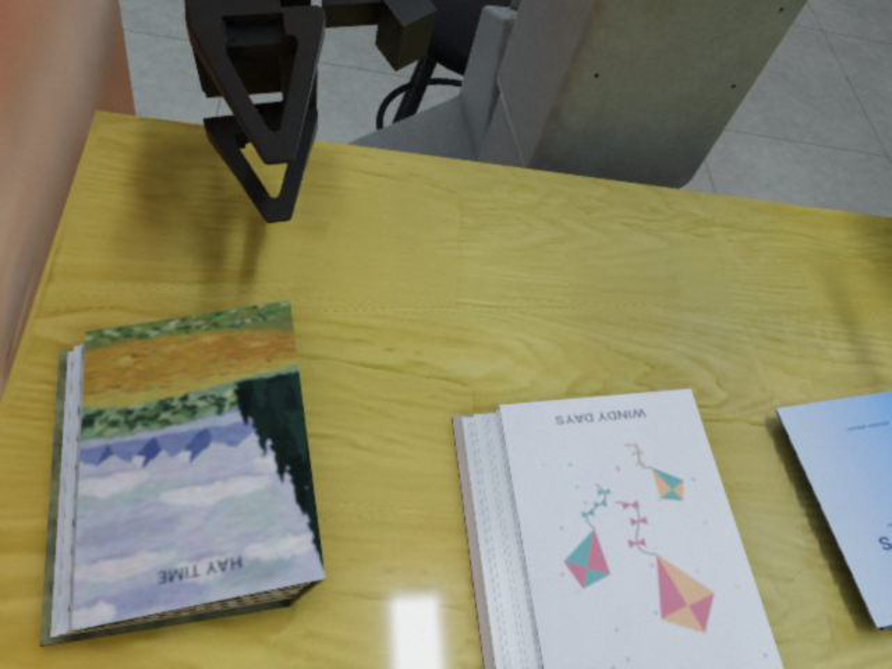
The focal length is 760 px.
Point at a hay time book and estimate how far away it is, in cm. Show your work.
Pixel: (216, 487)
Endpoints: (145, 322), (183, 623)
Apparent span = √((183 − 145)² + (623 − 322)²) = 303 px
Physical span ≈ 17.5 cm
Distance from the camera = focal length × physical span ÷ apparent span = 760 × 17.5 ÷ 303 = 43.9 cm
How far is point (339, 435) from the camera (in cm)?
47.2
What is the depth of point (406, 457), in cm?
47.3
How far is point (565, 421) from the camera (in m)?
0.484
